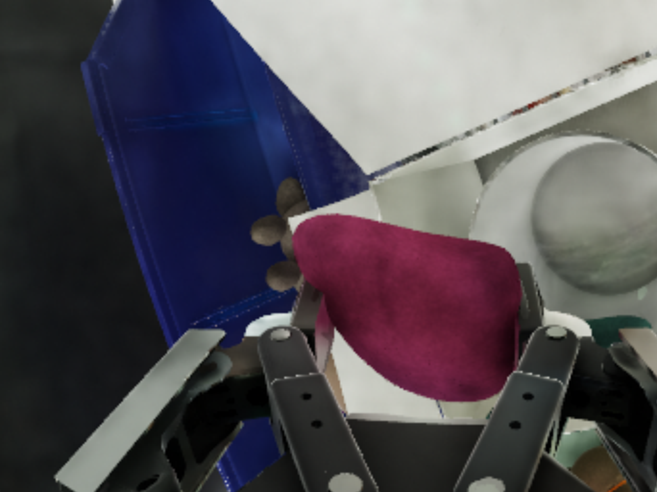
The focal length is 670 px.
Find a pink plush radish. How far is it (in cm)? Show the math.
Location: (379, 293)
Opposite edges: (322, 293), (514, 331)
Size in the image = √((514 - 322)² + (331 - 293)²) = 196 px
Physical size ≈ 5.3 cm
Distance = focal length · physical size / size in the image = 670 · 5.3 / 196 = 18.1 cm
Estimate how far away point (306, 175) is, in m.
0.302
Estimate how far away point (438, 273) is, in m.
0.172
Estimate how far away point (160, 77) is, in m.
0.398
